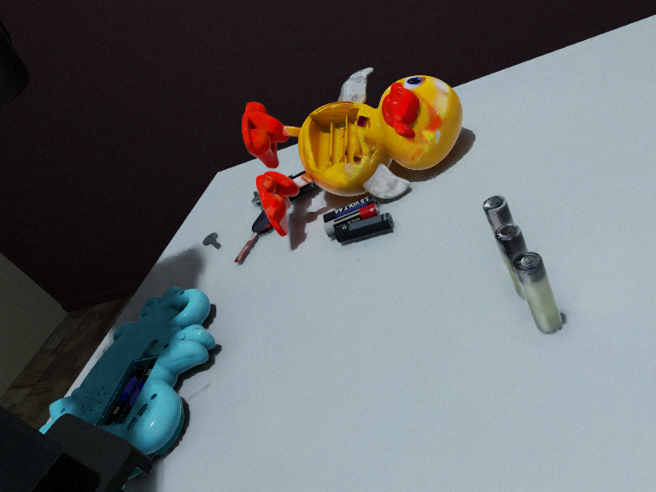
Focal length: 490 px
Operator: How much distance separates the camera from point <360, 301>?
Robot: 35.6 cm
Operator: What depth would a depth sensor at the camera report for the black battery at <354, 227>?
Robot: 40.7 cm
Operator: Please estimate how far the black battery at <354, 227> lies from the yellow toy duck at <426, 127>.
Robot: 10.1 cm
Operator: How far away does the yellow toy duck at <426, 127> sit from the point where this was shot?
Robot: 40.3 cm
